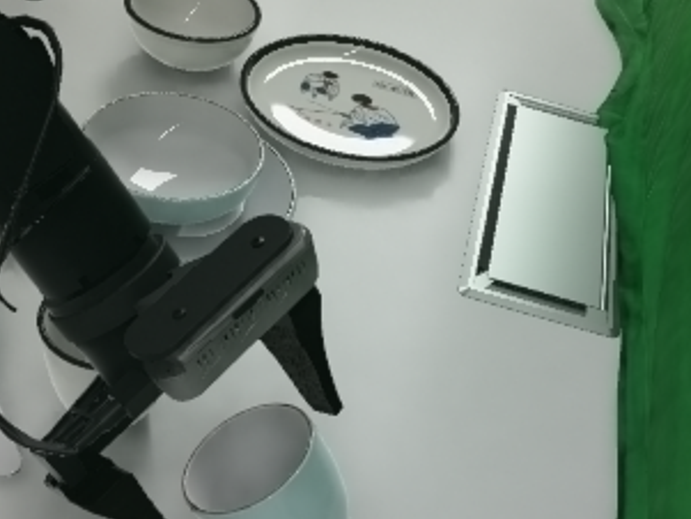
what is distance between the white bowl at (189, 10) and the white plate at (382, 83)
[1] 12.7 centimeters
[2] 18.4 centimeters
[3] 26.4 centimeters
[4] 38.0 centimeters
Answer: [2]
What's the camera depth reading for the white bowl at (189, 10)?
[1] 89.7 centimeters
[2] 196.4 centimeters
Answer: [1]
Estimate depth: the metal hatch at (538, 152).
[1] 86.6 centimeters
[2] 177.3 centimeters
Answer: [1]
Work out how much farther the white plate at (382, 83) lies from the camera than the light blue cup at (235, 478) does.
[1] 36.5 centimeters
[2] 20.5 centimeters
[3] 115.0 centimeters
[4] 64.7 centimeters
Answer: [1]
From the camera, how far is pixel (685, 455)?
[1] 194.2 centimeters
[2] 52.6 centimeters
[3] 101.1 centimeters
Answer: [2]
How far is pixel (680, 1) from me, looking through this camera?
[1] 94.3 centimeters
[2] 181.5 centimeters
Answer: [1]
